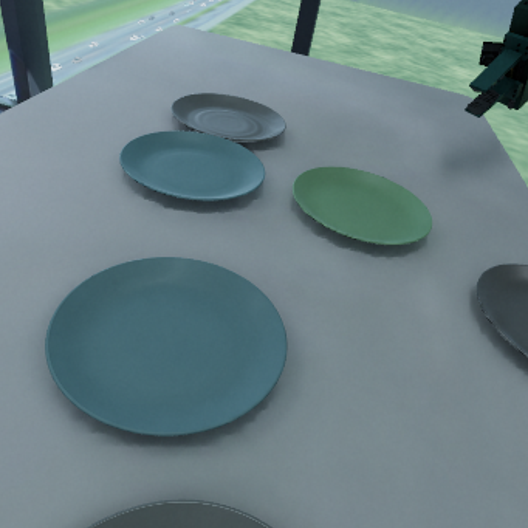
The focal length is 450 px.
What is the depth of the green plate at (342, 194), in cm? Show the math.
Physical span ≈ 18.3 cm
Opposite edges: (292, 182), (431, 229)
Apparent span = √((431 - 292)² + (229 - 182)²) = 147 px
Distance = focal length × physical span / apparent span = 450 × 18.3 / 147 = 56.0 cm
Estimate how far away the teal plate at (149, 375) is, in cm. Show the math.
Physical span ≈ 18.1 cm
Opposite edges: (44, 346), (288, 346)
Apparent span = 288 - 44 = 244 px
Distance = focal length × physical span / apparent span = 450 × 18.1 / 244 = 33.4 cm
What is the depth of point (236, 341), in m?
0.373
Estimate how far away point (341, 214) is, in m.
0.565
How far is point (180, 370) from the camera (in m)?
0.340
